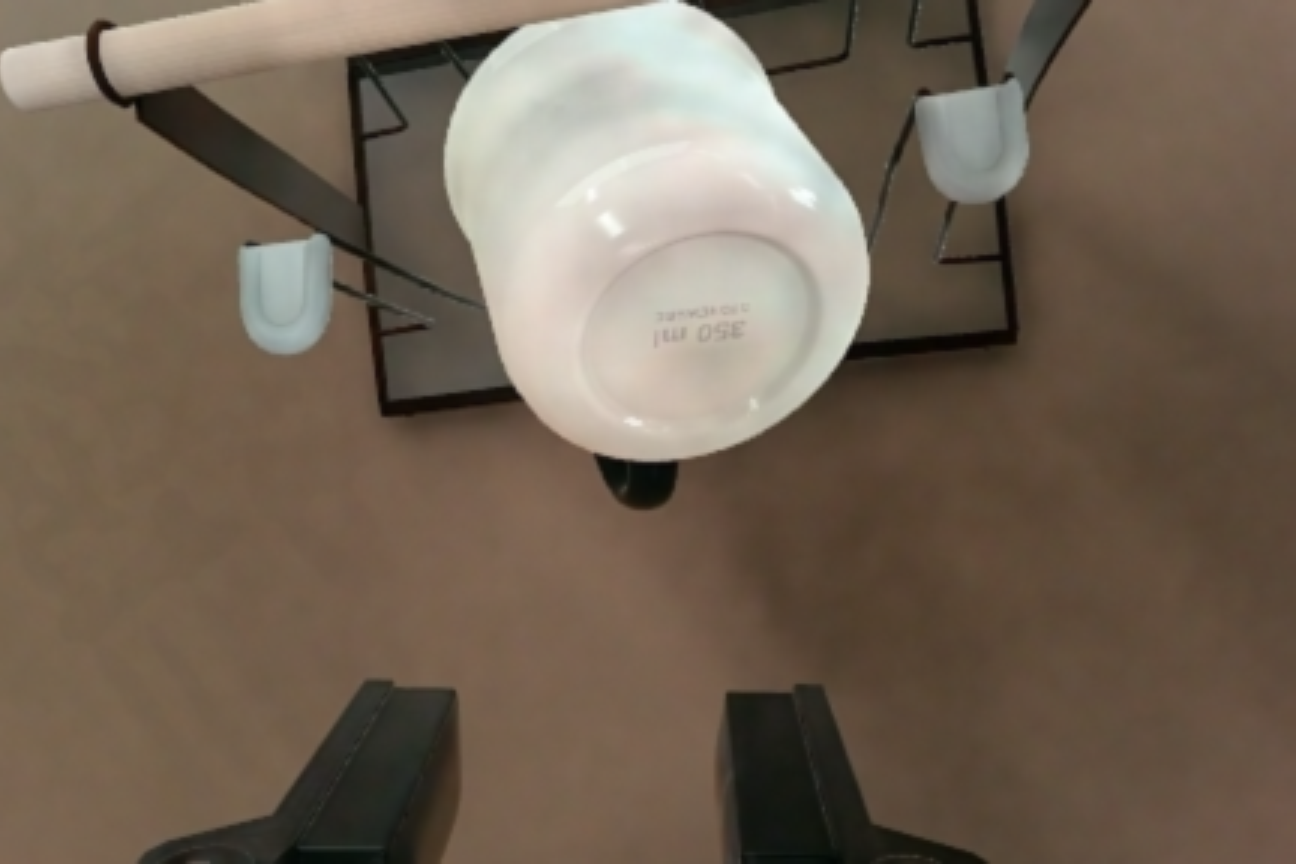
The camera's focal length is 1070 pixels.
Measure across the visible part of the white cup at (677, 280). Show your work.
Physical span ≈ 12.0 cm
Edge pixels: (504, 41), (779, 420)
Span in the image = √((779 − 504)² + (420 − 41)²) = 468 px
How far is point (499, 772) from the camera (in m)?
0.384
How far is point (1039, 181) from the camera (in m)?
0.371
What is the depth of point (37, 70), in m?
0.236
